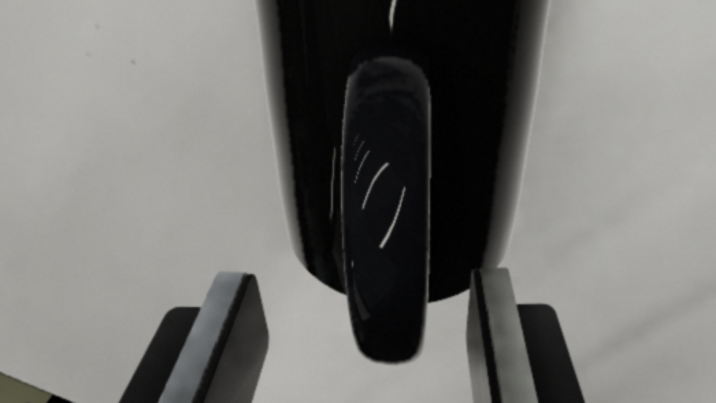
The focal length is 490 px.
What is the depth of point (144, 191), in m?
0.243
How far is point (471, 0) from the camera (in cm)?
10.1
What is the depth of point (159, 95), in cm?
21.3
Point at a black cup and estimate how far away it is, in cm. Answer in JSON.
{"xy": [441, 60], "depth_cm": 10.7}
